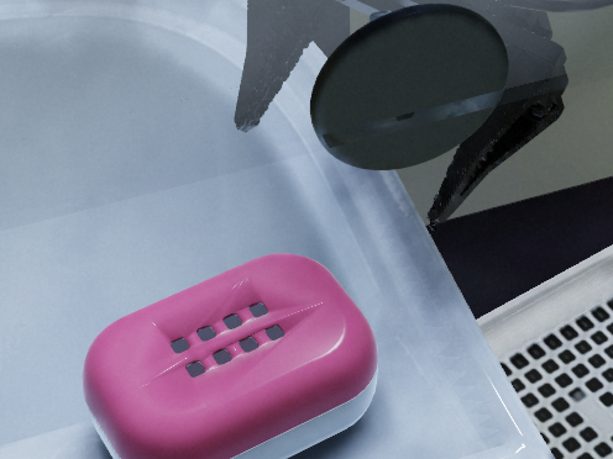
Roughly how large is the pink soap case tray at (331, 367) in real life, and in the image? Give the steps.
Actual size ≈ 11.4 cm
Edges: (99, 425), (353, 302)
Size in pixels = √((353 - 99)² + (425 - 302)²) = 282 px
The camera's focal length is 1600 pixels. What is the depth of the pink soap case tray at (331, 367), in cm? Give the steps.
Distance = focal length · actual size / size in pixels = 1600 · 11.4 / 282 = 64.7 cm
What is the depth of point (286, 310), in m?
0.656
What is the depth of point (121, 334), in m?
0.649
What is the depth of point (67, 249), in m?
0.865
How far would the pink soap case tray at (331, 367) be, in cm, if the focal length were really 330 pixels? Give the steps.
Distance = focal length · actual size / size in pixels = 330 · 11.4 / 282 = 13.3 cm
